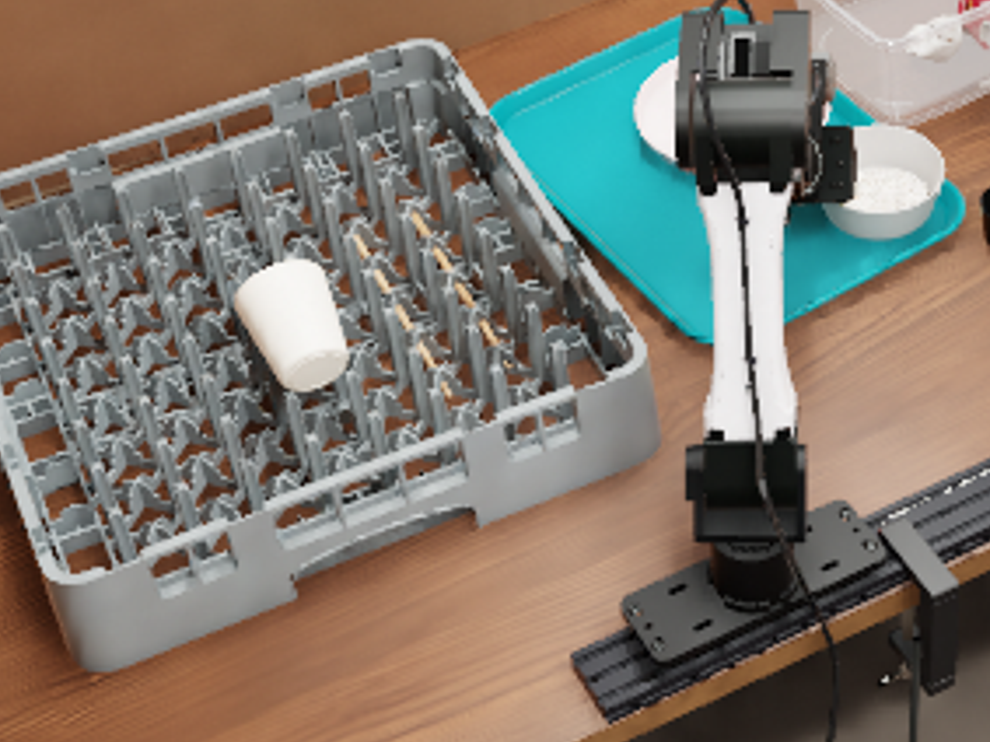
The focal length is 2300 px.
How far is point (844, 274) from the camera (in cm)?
204.2
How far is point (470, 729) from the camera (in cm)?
171.7
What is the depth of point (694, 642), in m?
1.705
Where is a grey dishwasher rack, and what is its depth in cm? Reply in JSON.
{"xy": [491, 484], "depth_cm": 183.4}
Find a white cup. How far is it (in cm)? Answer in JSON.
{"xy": [285, 313], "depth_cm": 182.1}
